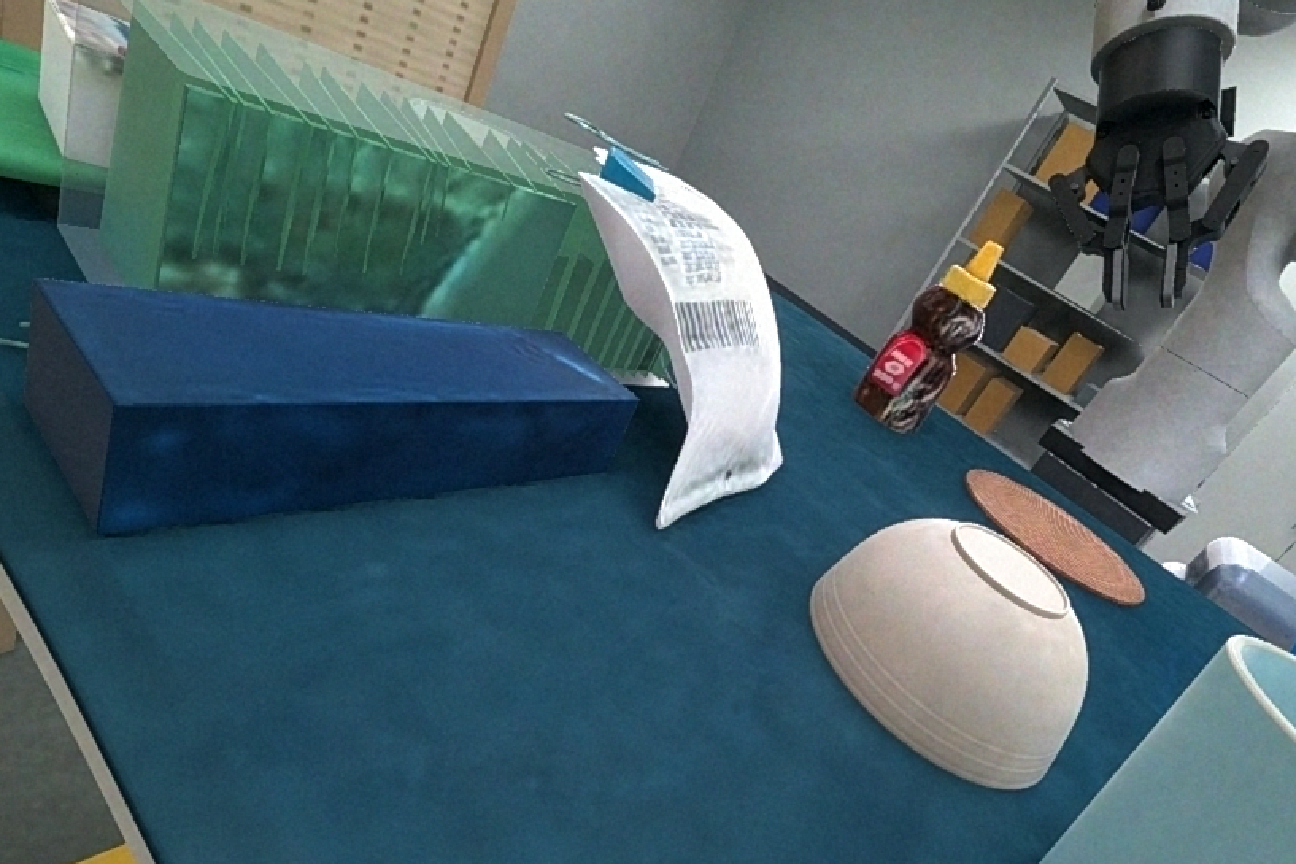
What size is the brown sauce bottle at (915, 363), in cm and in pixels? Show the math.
Real size: about 11.3 cm
Edges: (878, 420), (960, 298)
Size in the image = sqrt((960 - 878)^2 + (420 - 298)^2) = 147 px
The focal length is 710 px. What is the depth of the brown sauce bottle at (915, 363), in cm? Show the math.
Distance from the camera = focal length * real size / size in the image = 710 * 11.3 / 147 = 54.6 cm
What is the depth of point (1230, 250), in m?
0.75
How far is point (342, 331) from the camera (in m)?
0.22
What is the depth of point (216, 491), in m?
0.18
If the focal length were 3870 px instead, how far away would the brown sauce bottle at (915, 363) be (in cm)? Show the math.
Distance from the camera = focal length * real size / size in the image = 3870 * 11.3 / 147 = 297.5 cm
